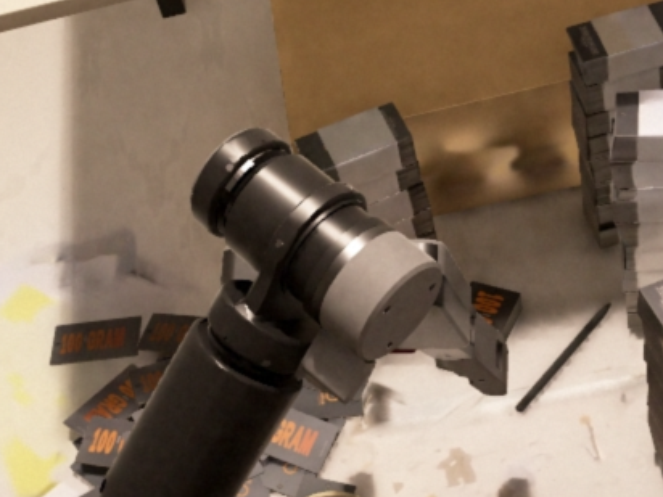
Need the closer of the surface at <631, 462> and the surface at <171, 209> to the camera.
1. the surface at <631, 462> 2. the surface at <171, 209>
1. the surface at <631, 462>
Need the closer of the surface at <441, 28> and the surface at <621, 119> to the camera.
1. the surface at <621, 119> 2. the surface at <441, 28>
1. the surface at <621, 119>
Need the closer of the surface at <462, 480> and the surface at <10, 24> to the camera.
1. the surface at <10, 24> 2. the surface at <462, 480>
1. the surface at <10, 24>
Report the depth value at the surface at <192, 336>.
1. 1.10m 2. 0.70m
2. 0.70m
